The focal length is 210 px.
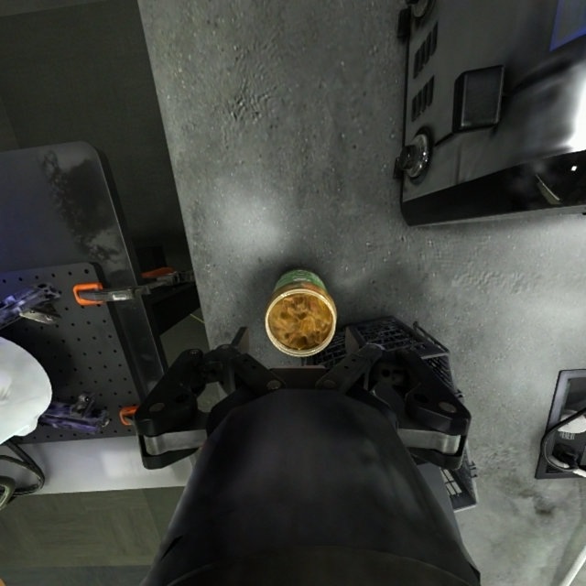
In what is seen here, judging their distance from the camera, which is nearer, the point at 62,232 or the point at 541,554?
the point at 62,232

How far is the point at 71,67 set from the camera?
1.05 m

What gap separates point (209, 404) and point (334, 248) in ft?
5.40

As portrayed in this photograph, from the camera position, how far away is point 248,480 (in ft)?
0.14

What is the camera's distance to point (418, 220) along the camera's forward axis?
25.6cm

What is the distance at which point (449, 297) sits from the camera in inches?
12.42

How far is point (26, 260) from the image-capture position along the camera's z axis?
0.32m

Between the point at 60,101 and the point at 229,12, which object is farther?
the point at 60,101

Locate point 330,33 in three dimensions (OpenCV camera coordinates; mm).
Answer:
(43, -295, 242)

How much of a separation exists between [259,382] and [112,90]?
1.69m

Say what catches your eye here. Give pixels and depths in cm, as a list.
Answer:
- black power cable [566,450]: 38.5 cm
- peanut butter jar [303,301]: 21.4 cm
- white cable [569,577]: 44.5 cm

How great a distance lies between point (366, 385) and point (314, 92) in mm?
324

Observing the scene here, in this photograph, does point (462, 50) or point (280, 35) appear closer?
point (462, 50)

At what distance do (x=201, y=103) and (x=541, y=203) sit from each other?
1.134ft

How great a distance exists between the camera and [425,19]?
7.99 inches

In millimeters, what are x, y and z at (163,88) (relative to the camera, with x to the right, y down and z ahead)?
(-158, -249, 260)

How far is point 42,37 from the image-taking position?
1027 millimetres

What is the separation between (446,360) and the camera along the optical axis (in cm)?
21.2
